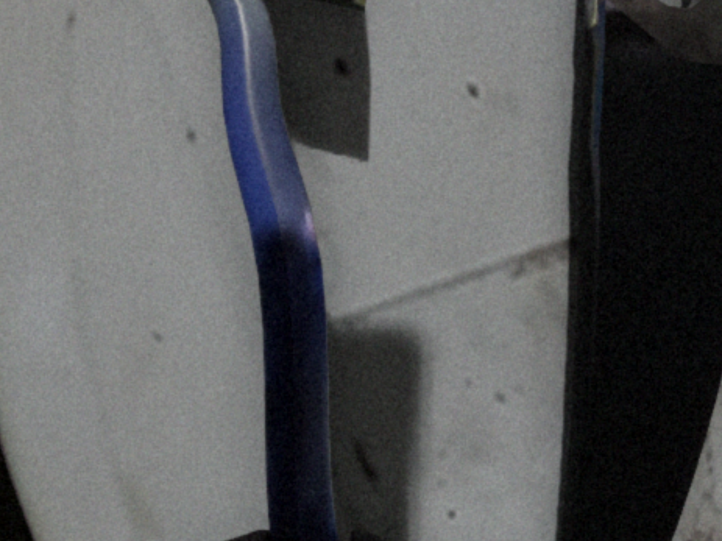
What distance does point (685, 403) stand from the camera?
10.3 centimetres

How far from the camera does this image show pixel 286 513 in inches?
3.14

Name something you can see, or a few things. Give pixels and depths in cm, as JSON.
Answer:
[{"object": "black handled adjustable wrench", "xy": [654, 312], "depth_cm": 10.1}]

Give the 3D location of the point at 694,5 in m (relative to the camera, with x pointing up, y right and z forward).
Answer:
(0.054, 0.064, 0.099)

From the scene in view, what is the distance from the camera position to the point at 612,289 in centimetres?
10.0

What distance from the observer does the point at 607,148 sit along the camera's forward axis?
9.8 cm

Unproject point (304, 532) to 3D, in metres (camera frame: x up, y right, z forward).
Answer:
(-0.037, -0.008, 0.080)

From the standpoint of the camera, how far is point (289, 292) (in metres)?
0.08

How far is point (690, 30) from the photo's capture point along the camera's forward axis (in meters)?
0.10

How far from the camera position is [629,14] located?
9.9 cm

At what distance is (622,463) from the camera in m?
0.10
